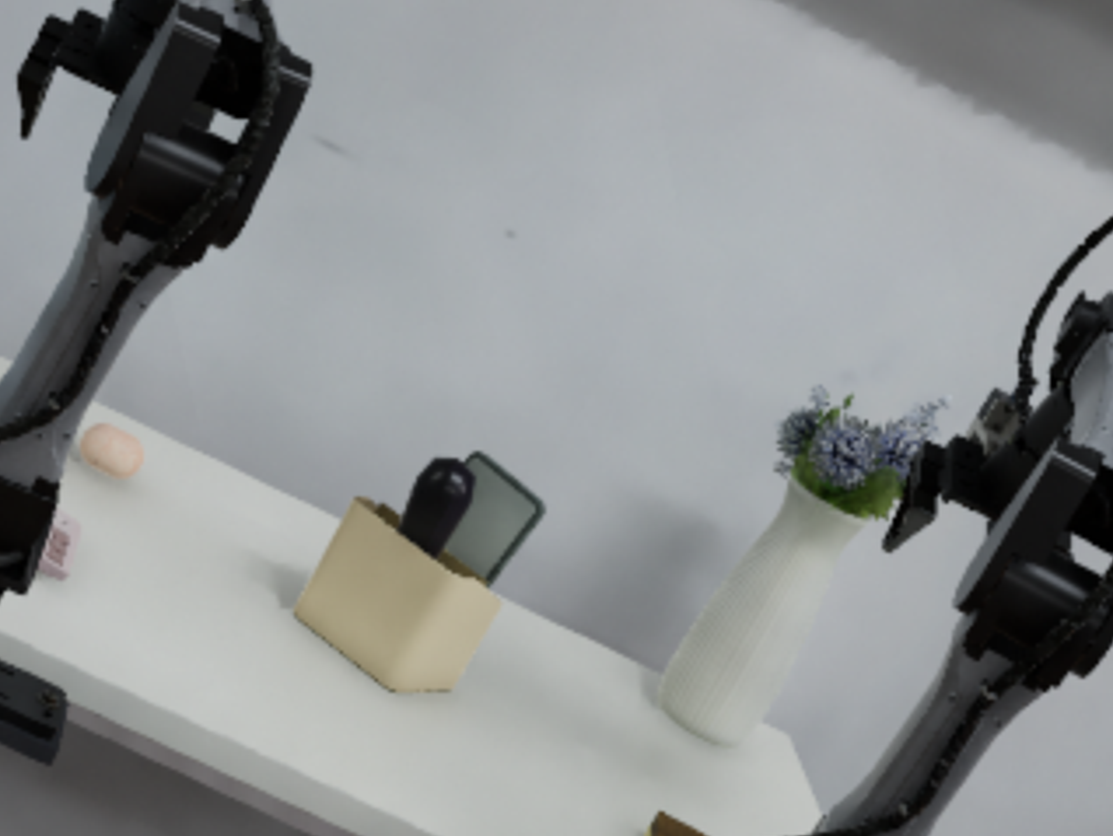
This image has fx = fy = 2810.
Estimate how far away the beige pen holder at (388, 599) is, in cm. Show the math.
Real span ≈ 14.5 cm
Edges: (326, 551), (468, 660)
Apparent span = √((468 − 326)² + (660 − 551)²) = 179 px
Depth = focal length × real span ÷ apparent span = 2810 × 14.5 ÷ 179 = 227.6 cm
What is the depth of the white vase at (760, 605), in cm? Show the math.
Real span ≈ 23.6 cm
Edges: (693, 734), (818, 498)
Apparent span = √((818 − 693)² + (734 − 498)²) = 267 px
Depth = focal length × real span ÷ apparent span = 2810 × 23.6 ÷ 267 = 248.4 cm
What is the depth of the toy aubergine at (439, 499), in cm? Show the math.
Real span ≈ 7.3 cm
Edges: (416, 545), (458, 462)
Apparent span = √((458 − 416)² + (545 − 462)²) = 93 px
Depth = focal length × real span ÷ apparent span = 2810 × 7.3 ÷ 93 = 220.6 cm
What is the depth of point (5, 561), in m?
1.794
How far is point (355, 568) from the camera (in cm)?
222.0
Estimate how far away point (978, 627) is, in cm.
174.8
